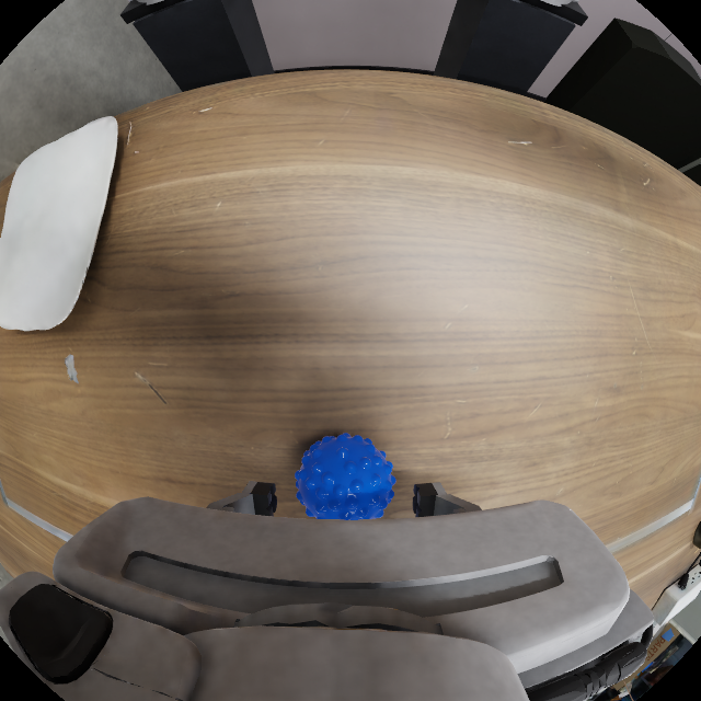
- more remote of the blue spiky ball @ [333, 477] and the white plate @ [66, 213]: the white plate
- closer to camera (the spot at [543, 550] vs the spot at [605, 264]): the spot at [543, 550]
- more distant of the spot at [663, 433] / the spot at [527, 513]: the spot at [663, 433]
